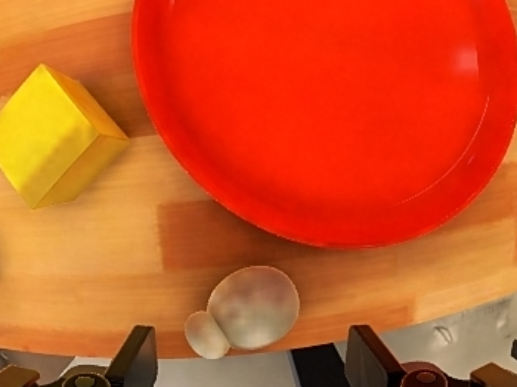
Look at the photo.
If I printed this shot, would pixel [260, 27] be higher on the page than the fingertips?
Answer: yes
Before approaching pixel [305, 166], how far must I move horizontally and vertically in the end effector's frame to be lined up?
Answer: right by 2.3 cm, then up by 6.6 cm
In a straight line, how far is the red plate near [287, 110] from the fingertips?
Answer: roughly 9.5 cm
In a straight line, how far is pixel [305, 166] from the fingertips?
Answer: roughly 7.5 cm
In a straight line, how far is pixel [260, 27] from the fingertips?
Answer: roughly 12.9 cm
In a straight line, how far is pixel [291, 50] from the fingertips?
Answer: roughly 12.0 cm
